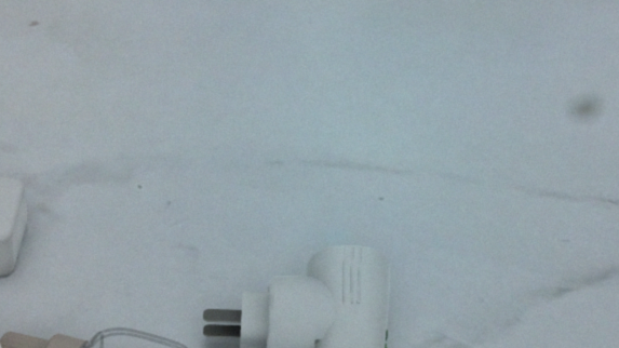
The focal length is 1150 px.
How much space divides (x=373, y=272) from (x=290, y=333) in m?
0.04

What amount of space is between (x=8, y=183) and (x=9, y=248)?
32mm

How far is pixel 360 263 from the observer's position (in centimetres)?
48.6

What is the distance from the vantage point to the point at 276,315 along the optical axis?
474 mm

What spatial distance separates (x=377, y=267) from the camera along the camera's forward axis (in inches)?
19.29

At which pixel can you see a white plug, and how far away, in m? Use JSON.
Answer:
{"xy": [321, 343], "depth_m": 0.473}

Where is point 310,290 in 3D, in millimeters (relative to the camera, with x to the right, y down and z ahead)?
(1, 48, 482)

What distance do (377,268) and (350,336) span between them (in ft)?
0.12

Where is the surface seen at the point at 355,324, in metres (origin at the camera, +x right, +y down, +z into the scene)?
(0.019, 0.062, 0.472)

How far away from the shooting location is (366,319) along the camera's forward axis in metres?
0.47

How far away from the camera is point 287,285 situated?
48.3cm

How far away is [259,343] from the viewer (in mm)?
482

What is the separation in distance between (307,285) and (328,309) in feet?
0.05

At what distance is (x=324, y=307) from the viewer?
18.77 inches

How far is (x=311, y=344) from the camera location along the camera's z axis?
474 millimetres
